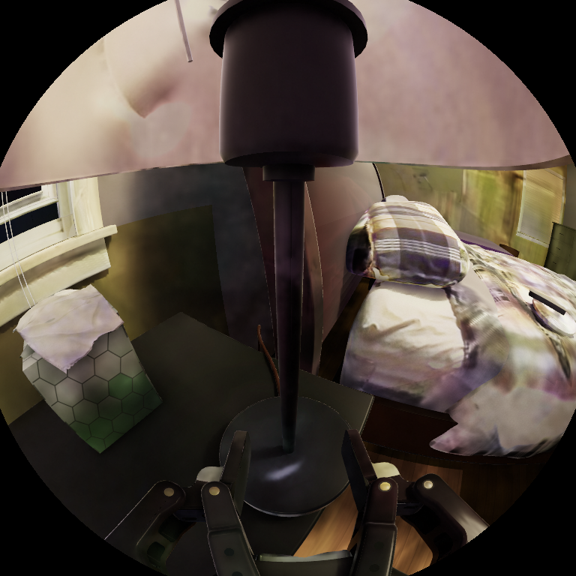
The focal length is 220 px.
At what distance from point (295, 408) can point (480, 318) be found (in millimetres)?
554

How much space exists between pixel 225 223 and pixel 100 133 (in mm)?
531

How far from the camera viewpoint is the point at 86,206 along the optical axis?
238 millimetres

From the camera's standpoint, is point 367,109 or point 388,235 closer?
point 367,109

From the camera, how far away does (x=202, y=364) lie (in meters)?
0.267

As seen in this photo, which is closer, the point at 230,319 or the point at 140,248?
the point at 140,248

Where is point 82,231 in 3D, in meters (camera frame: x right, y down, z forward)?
(-0.359, -0.099, 0.243)

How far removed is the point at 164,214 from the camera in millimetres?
414

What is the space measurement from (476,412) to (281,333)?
1.699ft

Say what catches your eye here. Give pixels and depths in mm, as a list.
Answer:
- crumpled tissue (67, 346): 91 mm
- plaid pillow (391, 238): 529 mm

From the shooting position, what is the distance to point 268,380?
24.7 centimetres

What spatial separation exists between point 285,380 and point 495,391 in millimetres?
483

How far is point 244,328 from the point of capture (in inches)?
31.30

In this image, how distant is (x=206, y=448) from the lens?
0.159m

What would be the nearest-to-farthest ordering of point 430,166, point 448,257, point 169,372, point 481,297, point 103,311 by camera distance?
1. point 430,166
2. point 103,311
3. point 169,372
4. point 448,257
5. point 481,297

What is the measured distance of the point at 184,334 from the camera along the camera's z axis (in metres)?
0.322

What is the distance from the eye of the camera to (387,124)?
109 millimetres

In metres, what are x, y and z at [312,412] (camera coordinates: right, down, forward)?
(0.023, 0.116, 0.177)
